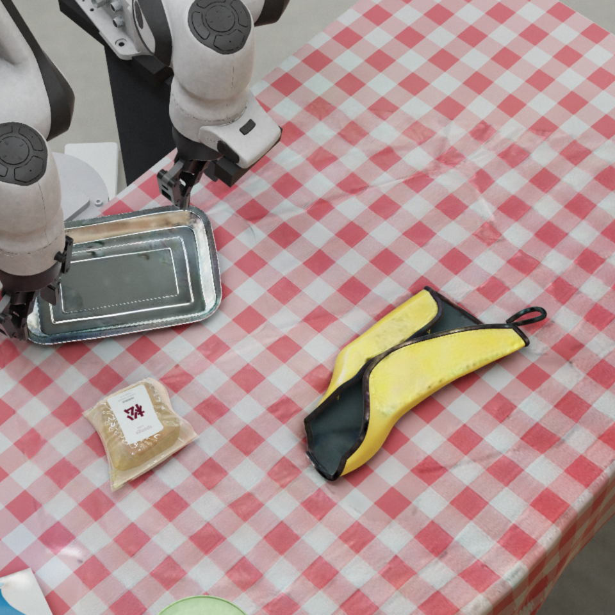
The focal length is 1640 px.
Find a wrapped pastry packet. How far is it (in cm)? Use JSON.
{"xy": [155, 430], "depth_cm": 186.9}
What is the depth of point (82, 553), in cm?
183.7
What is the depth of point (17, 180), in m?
1.639
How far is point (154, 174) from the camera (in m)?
2.139
